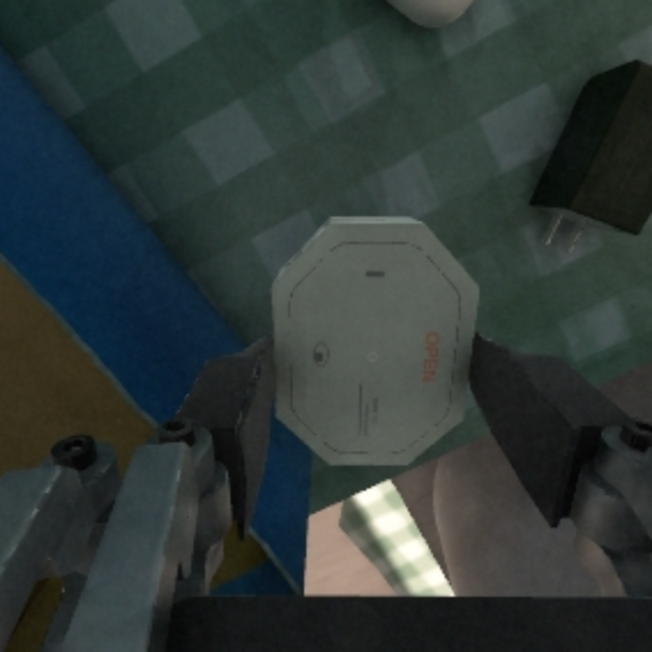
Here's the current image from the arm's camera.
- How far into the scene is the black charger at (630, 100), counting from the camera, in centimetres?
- 17.7 centimeters
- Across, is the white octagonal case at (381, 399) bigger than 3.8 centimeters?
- yes
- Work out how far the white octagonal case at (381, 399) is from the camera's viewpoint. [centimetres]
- 11.8 centimeters
